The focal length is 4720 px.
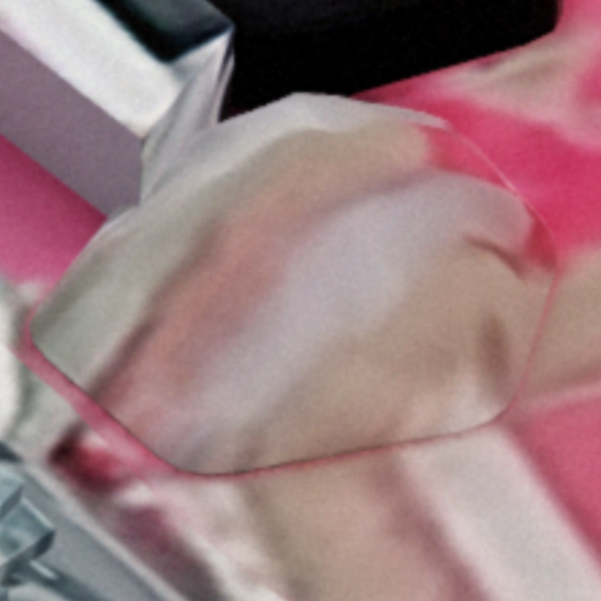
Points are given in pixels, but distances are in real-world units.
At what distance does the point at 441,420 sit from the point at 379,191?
0.066 m

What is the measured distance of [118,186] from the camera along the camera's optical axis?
3.958ft

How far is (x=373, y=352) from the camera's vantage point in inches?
45.61

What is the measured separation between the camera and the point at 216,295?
116.8cm

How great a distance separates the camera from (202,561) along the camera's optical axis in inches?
43.90

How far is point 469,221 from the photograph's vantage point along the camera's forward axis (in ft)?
3.908

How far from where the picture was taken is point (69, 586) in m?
1.083

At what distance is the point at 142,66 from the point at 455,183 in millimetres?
86

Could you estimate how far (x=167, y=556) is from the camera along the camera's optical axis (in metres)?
1.116

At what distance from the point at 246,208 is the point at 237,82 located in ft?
0.252

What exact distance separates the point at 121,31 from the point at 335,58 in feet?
0.207

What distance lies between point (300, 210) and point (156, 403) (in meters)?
0.065

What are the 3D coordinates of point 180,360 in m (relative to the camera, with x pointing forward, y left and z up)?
(1.166, 0.029, -0.015)

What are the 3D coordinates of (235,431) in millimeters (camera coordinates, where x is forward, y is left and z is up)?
(1144, 16, -32)

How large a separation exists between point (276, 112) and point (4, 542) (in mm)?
187

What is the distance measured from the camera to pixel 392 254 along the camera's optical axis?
46.21 inches

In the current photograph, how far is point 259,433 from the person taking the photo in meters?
1.145

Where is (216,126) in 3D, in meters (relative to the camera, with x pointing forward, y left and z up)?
(1.221, 0.022, 0.045)
